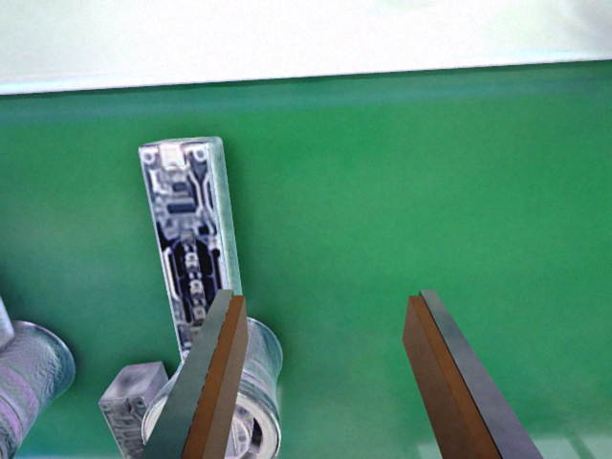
Q1. What is the distance between the camera and the point at (199,374) (mm)?
A1. 66 mm.

Q2. In the actual world, the point at (603,70) is how far from the point at (188,239) (mm)?
A2. 175 mm.

Q3. How far is the point at (98,67) away from the point at (370,93) (mm)?
A3. 104 mm.

Q4. What's the distance to the point at (370,93) from the camera position (mm)?
A4. 144 mm.

Q5. What's the camera depth reading for the point at (603,70) (mm)?
A5. 141 mm.

Q6. Find how much deeper the point at (336,386) is than the point at (98,67) in this image. Give it in mm.
A6. 88 mm.

